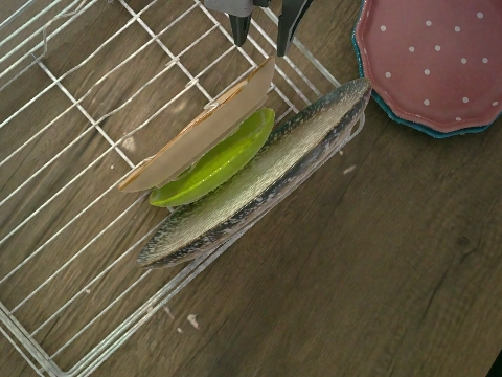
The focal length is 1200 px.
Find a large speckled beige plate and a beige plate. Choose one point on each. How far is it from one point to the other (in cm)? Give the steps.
Large speckled beige plate: pixel (224, 203), depth: about 115.3 cm
Beige plate: pixel (208, 131), depth: about 107.0 cm
Gap in the image plane: about 6.7 cm
Depth gap = 115.3 - 107.0 = 8.3 cm
Total distance = sqrt(gap in the image plane^2 + depth gap^2) = sqrt(6.7^2 + 8.3^2) = 10.7 cm
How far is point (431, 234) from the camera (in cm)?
128.0
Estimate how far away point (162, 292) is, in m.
1.17
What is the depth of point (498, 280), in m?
1.28
